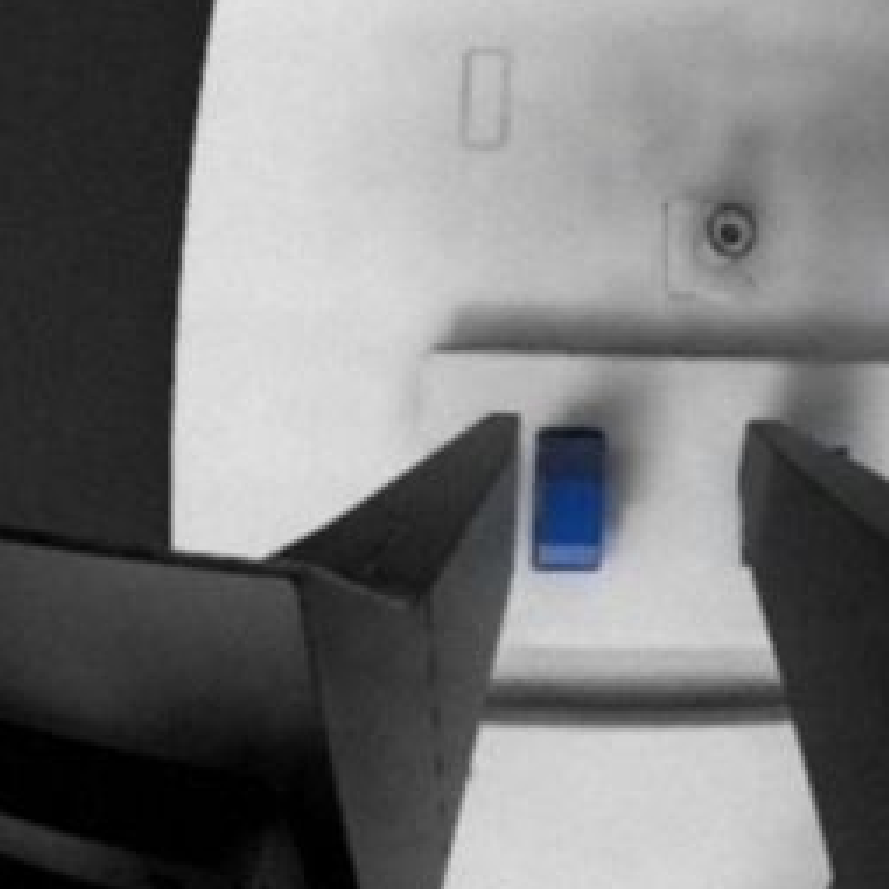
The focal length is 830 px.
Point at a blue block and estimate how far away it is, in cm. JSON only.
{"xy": [575, 512], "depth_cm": 12.1}
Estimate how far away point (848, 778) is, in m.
0.07
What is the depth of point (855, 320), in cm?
14.7
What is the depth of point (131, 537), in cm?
15.4
